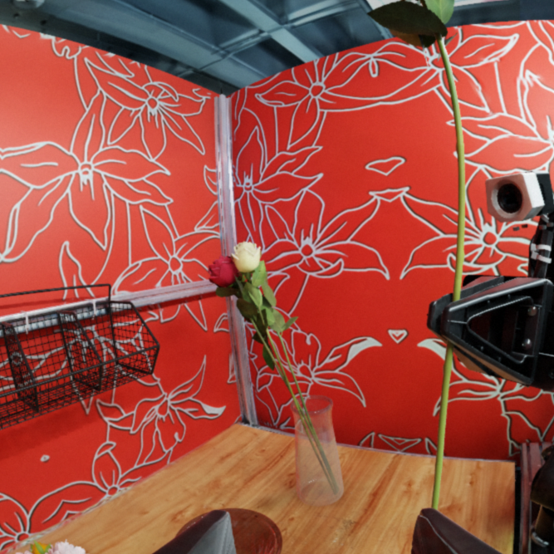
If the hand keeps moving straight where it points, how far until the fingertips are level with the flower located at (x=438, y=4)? ~12.4 centimetres.
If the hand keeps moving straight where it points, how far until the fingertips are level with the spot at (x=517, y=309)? ~12.8 centimetres.
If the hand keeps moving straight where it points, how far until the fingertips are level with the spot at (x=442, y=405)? ~11.3 centimetres.
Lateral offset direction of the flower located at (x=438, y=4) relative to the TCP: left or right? Right.
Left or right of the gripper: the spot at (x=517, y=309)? Right.
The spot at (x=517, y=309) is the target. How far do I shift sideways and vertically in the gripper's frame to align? 12.2 centimetres right and 2.9 centimetres up.
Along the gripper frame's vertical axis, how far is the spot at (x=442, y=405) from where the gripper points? 2.3 centimetres down.
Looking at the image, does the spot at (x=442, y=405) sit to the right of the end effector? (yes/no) Yes.
